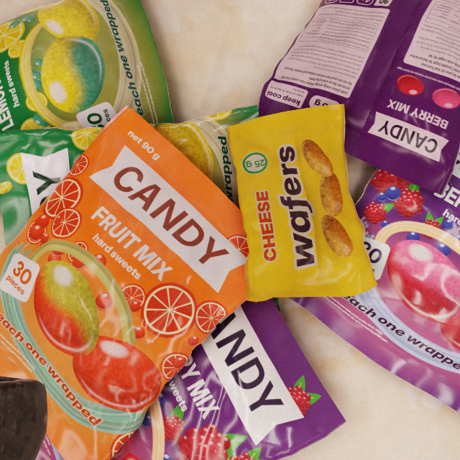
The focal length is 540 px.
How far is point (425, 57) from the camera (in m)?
0.312
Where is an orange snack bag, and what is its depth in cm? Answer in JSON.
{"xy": [101, 350], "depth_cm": 27.4}
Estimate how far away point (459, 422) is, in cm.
32.0
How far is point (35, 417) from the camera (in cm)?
9.9
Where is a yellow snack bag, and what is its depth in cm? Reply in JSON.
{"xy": [297, 174], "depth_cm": 30.5}
